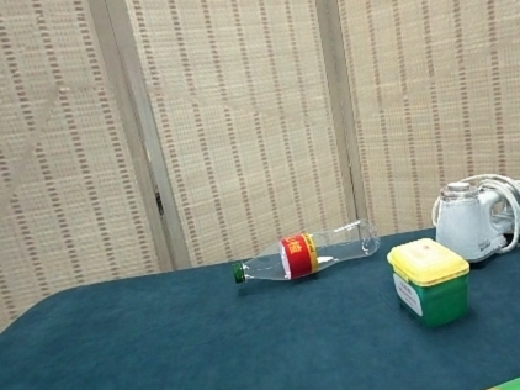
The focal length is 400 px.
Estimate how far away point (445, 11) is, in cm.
83.2
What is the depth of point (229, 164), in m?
0.867
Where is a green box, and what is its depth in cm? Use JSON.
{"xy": [426, 301], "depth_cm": 44.2}
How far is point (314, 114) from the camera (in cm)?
97.7
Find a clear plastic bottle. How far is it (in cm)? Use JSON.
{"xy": [364, 242], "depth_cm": 62.8}
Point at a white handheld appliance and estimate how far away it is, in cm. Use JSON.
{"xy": [470, 222], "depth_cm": 55.7}
